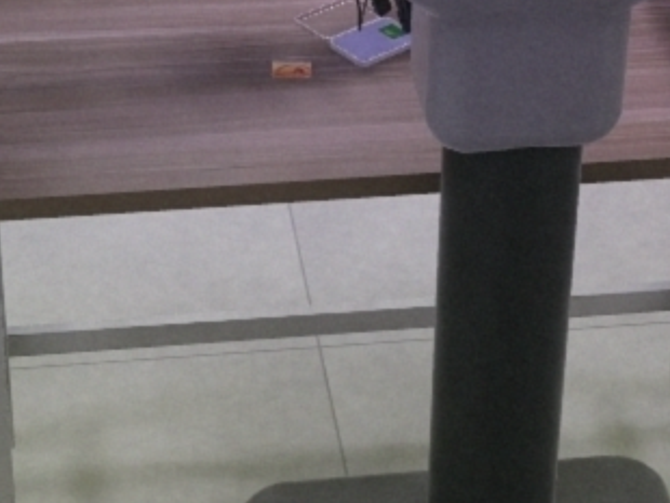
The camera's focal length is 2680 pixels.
Pick the farther one: the surface at (x=208, y=126) or the surface at (x=295, y=445). The surface at (x=295, y=445)
Distance of the surface at (x=22, y=139) from the lens? Give it in centimeters. No need to be exact. Say it as you would aloud. Two hundred sixty-four centimetres
Check whether the distance from the camera to the surface at (x=612, y=33) is below 100 centimetres. No
The surface at (x=7, y=298) is how far from the camera? Give it in centimeters. No need to be exact. Say it as you would aloud. Three hundred sixty-seven centimetres
Depth estimate for the surface at (x=173, y=307), please. Give it in centimeters. No need to be exact. Say it as you would aloud. Three hundred sixty-six centimetres
I want to know how far the surface at (x=327, y=139) is from the camera. Give it in centimeters. No need to be exact. Say it as you would aloud. Two hundred sixty-five centimetres
Kindly provide the distance between the surface at (x=295, y=445) and the surface at (x=173, y=307). Give it in centimeters. No need to be exact. Say it as you would aloud. Thirty-four centimetres
Quick check: how far is the surface at (x=327, y=139) from the surface at (x=612, y=33)? Give it in centimeters. No need to be exact. Say it as you would aloud. Forty centimetres
